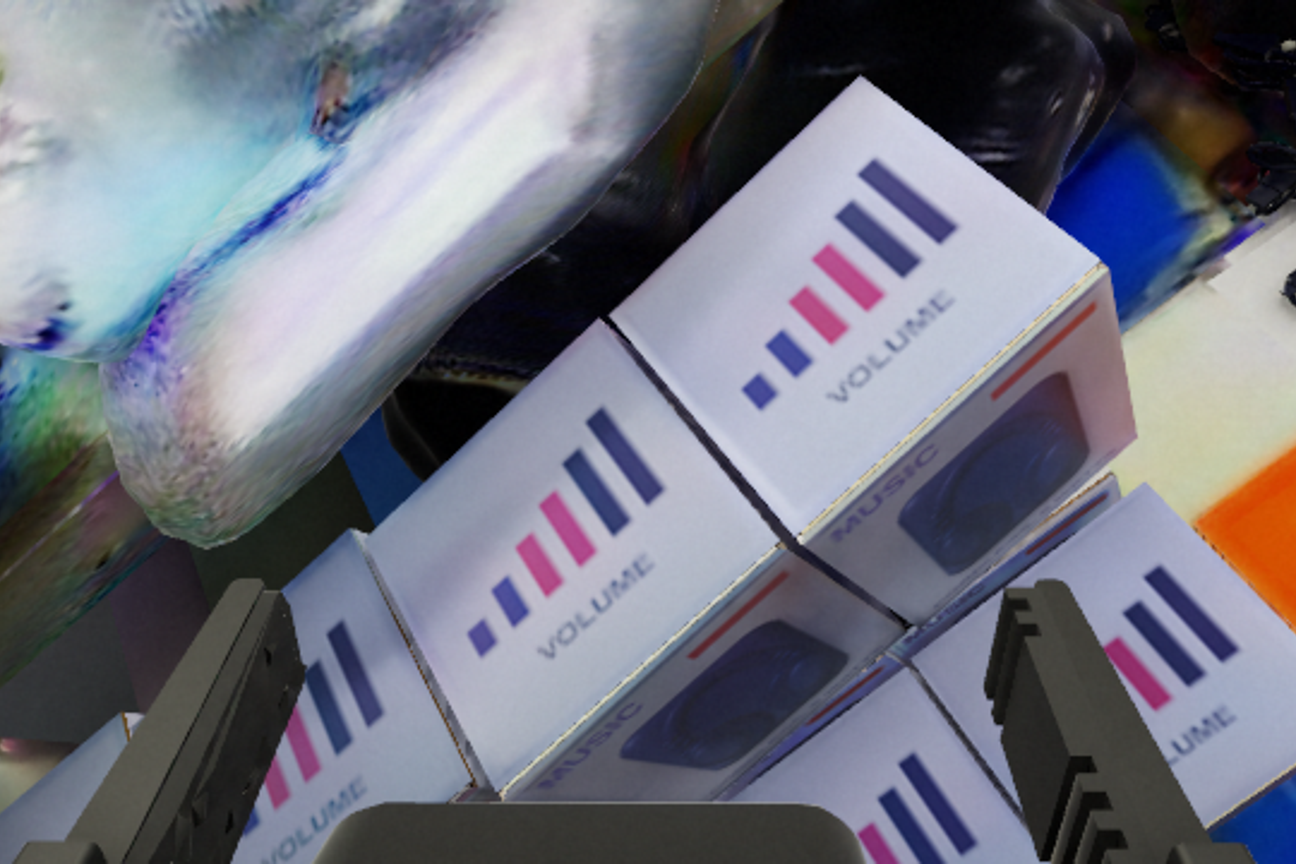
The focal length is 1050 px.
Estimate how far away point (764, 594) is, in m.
0.263
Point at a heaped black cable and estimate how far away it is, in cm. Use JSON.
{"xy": [1278, 159], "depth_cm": 56.9}
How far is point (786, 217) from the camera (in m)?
0.282
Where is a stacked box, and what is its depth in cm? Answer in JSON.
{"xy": [894, 339], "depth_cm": 25.7}
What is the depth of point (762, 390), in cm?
26.8
